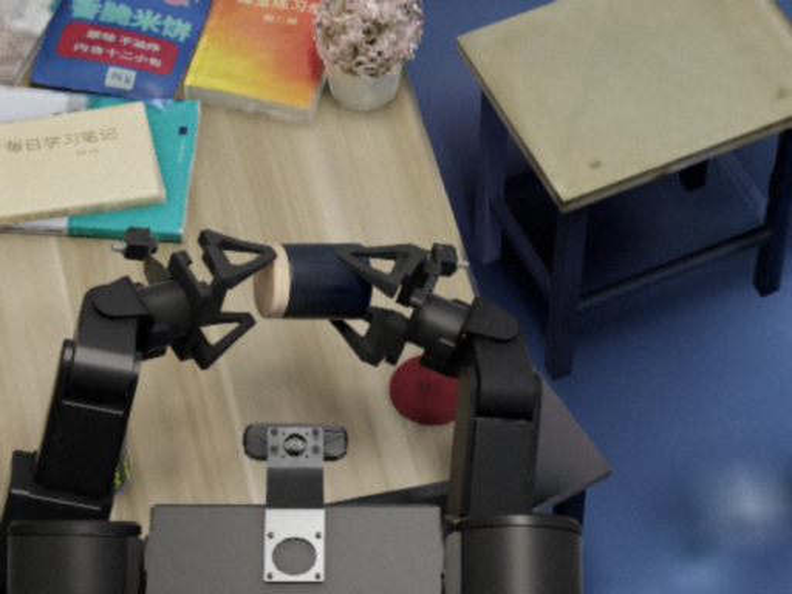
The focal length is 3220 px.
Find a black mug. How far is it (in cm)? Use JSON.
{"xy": [283, 294], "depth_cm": 323.4}
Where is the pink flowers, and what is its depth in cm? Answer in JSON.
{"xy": [378, 33], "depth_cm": 361.1}
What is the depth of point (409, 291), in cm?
329.2
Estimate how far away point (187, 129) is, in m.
3.680
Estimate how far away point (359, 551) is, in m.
2.859
